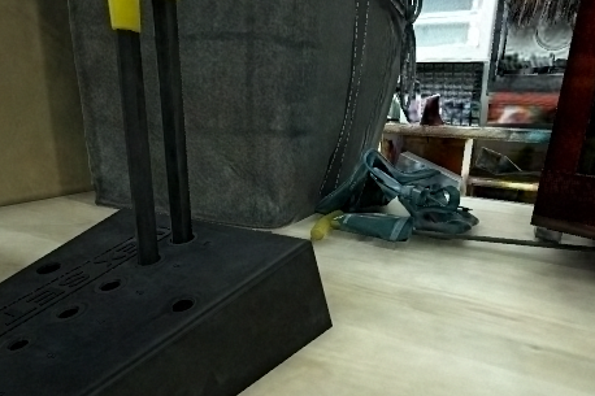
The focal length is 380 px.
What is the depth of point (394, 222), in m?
0.335
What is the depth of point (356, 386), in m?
0.164
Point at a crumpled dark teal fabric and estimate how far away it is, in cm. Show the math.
Position in the image: (359, 186)
Edge pixels: (340, 186), (474, 215)
Size in the image = √((474 - 340)² + (215 - 186)²) = 137 px
Real size ≈ 14.3 cm
Depth = focal length · real size / size in the image = 380 · 14.3 / 137 = 39.7 cm
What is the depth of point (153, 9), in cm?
16.4
